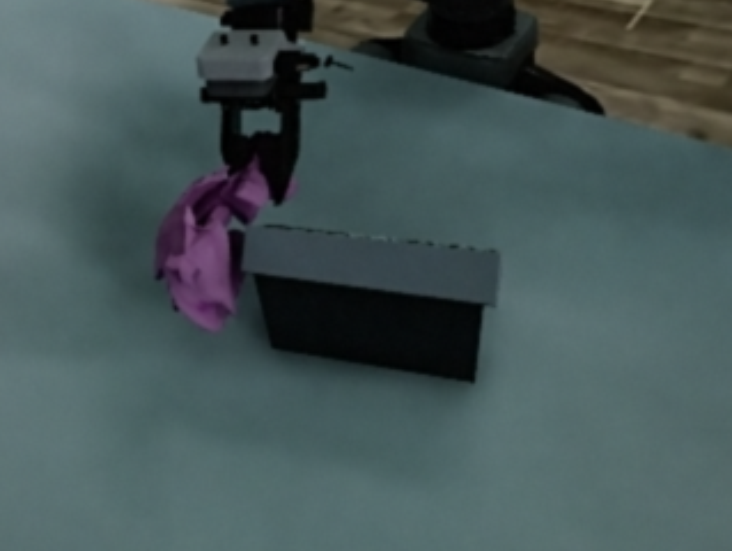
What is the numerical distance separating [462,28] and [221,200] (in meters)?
0.42

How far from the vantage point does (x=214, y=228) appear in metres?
0.42

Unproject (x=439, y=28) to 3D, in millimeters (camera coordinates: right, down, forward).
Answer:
(74, -268, 787)

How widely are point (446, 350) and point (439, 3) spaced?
42.7 centimetres

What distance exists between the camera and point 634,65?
6.819ft

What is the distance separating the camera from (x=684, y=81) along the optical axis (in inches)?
79.24

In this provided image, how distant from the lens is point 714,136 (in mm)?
1850

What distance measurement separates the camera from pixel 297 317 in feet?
1.54

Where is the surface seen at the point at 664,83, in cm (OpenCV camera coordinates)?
(76.1, -50.5, 201.1)

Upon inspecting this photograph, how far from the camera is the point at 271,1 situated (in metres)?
0.48

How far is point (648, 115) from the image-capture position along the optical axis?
6.297 ft

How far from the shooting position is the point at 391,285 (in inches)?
16.47

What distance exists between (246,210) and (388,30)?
6.479ft

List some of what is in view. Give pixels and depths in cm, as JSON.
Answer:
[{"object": "purple cloth", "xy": [200, 274], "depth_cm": 41.7}]
